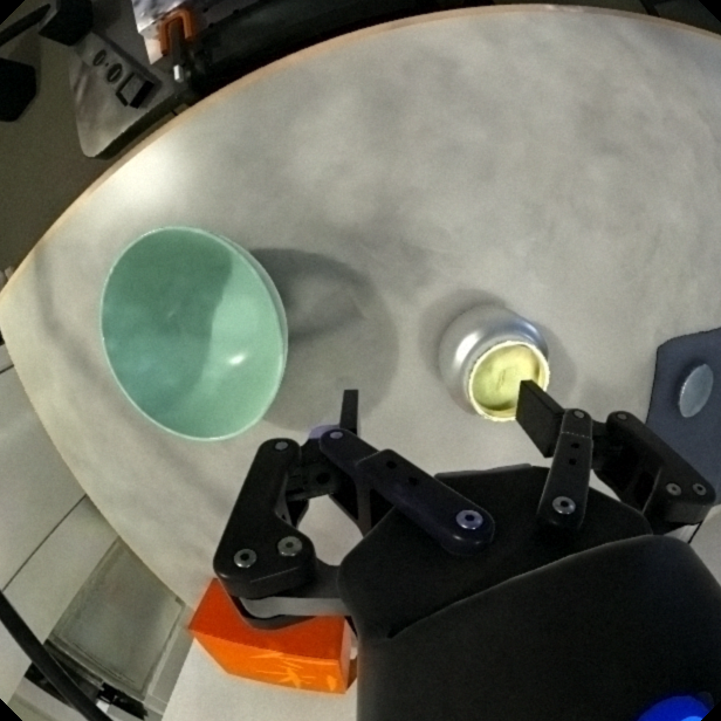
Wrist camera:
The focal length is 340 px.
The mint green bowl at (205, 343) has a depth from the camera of 273 mm.
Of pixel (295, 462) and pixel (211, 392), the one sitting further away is pixel (211, 392).
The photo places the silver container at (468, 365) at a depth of 212 mm.
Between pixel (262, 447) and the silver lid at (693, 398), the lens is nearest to pixel (262, 447).
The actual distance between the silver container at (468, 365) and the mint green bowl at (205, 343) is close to 214 mm.
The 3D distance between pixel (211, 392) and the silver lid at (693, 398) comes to 489 mm.
